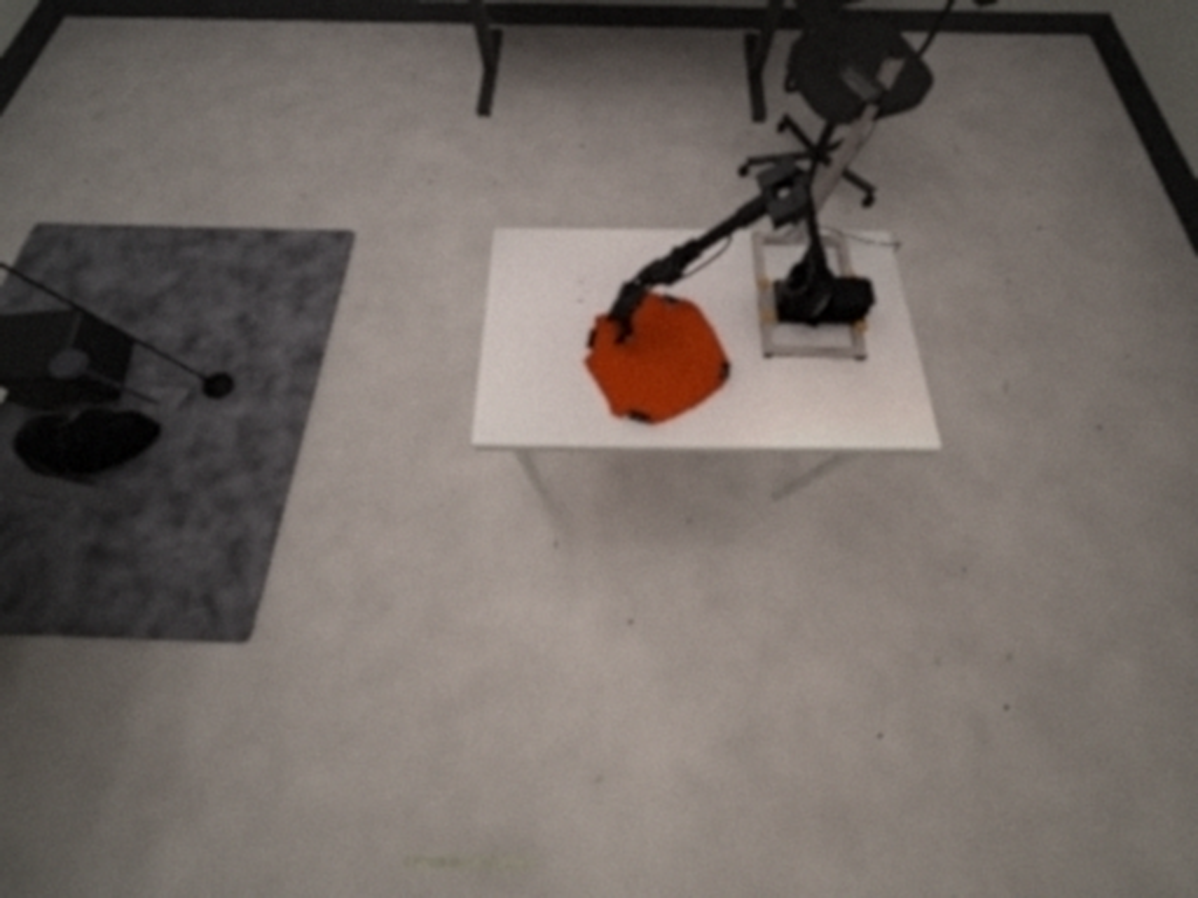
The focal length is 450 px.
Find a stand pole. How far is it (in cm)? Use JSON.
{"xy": [218, 389], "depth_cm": 177.1}
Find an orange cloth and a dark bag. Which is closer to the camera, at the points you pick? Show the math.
Orange cloth: at (689, 370), depth ≈ 99.5 cm
Dark bag: at (73, 447), depth ≈ 153.9 cm
Compare the depths: 99.5 < 153.9
Closer: orange cloth
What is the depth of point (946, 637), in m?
1.50
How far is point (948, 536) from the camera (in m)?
1.60
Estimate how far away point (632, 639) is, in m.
1.50
